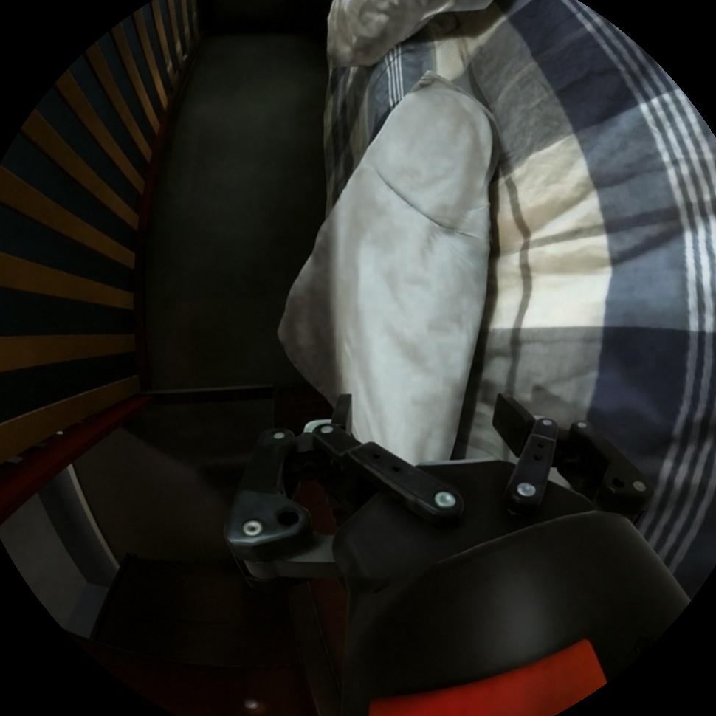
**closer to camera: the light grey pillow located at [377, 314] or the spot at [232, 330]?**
The light grey pillow located at [377, 314]

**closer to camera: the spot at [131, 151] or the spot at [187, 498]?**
The spot at [131, 151]

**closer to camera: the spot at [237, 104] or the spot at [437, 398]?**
The spot at [437, 398]

